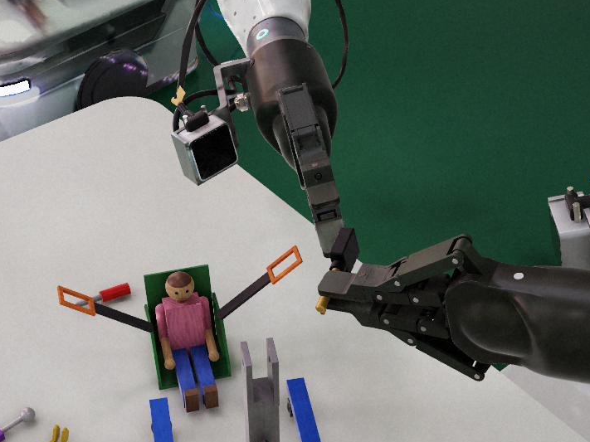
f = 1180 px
Q1. Is it the case that the doll at (177, 333) lies farther from the camera than the grey forked bar at (257, 403)?
Options: No | Yes
A1. Yes

Q2. How much farther into the scene does point (355, 104) lie than point (341, 257)?
Options: 4644 mm | 3034 mm | 7107 mm | 1983 mm
A2. 1983 mm

Q3. Tell which is farther away: point (19, 195) or point (365, 105).
Options: point (19, 195) | point (365, 105)
A3. point (365, 105)

Q4. Now determine: point (145, 383) or point (173, 105), which is farther from the camera?
Options: point (145, 383) | point (173, 105)
A4. point (173, 105)

Q5. Tell me how far into the scene point (312, 432) sits, measured from the camera.
Options: 548 mm | 1015 mm
A5. 1015 mm

Q6. From the grey forked bar at (257, 403), how far is the doll at (177, 333)?
Options: 134 mm | 226 mm | 382 mm
A6. 382 mm

